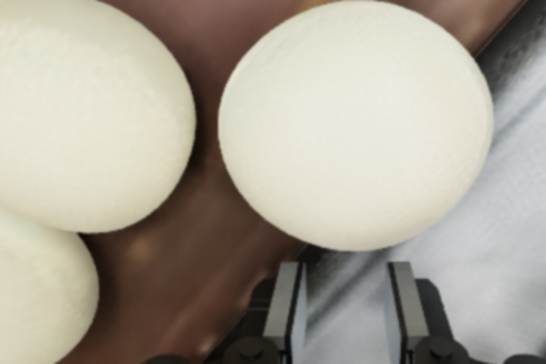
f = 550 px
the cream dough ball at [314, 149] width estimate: 0.06 m
